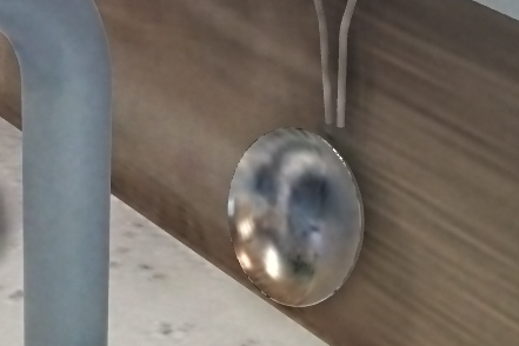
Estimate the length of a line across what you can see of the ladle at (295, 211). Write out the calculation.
Physical span ≈ 5.2 cm
Edges: (295, 127), (295, 306)
Apparent span = 306 − 127 = 179 px
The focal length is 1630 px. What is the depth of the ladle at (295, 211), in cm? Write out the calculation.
Distance = focal length × physical span / apparent span = 1630 × 5.2 / 179 = 47.4 cm
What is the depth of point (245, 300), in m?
0.532
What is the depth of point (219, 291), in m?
0.537
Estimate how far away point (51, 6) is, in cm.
32.2
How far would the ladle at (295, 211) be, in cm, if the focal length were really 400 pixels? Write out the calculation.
Distance = focal length × physical span / apparent span = 400 × 5.2 / 179 = 11.6 cm
